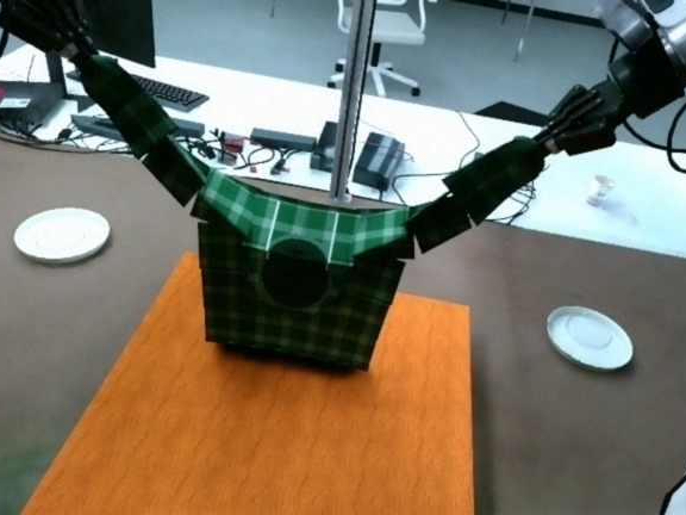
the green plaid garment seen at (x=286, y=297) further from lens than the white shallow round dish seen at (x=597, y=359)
nope
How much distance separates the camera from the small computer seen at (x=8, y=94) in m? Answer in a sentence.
It's about 1.70 metres away.
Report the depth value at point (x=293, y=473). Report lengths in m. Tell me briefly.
Looks like 0.83 metres.
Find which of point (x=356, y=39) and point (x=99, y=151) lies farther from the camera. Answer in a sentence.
It's point (x=99, y=151).
